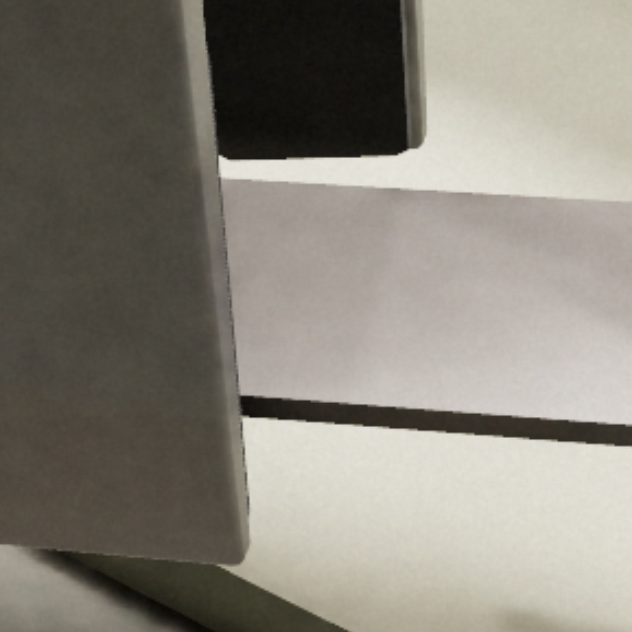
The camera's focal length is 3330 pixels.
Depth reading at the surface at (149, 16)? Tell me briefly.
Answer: The surface at (149, 16) sits about 11.2 inches away.
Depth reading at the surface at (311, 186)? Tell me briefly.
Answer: The surface at (311, 186) sits about 14.6 inches away.
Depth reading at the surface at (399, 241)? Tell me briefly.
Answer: The surface at (399, 241) sits about 14.1 inches away.
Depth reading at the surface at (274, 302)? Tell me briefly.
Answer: The surface at (274, 302) sits about 13.7 inches away.
